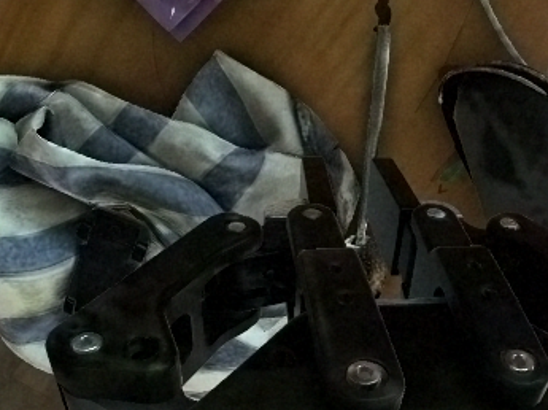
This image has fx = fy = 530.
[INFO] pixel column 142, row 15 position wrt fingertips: Left by 83 mm, up by 46 mm and forward by 92 mm
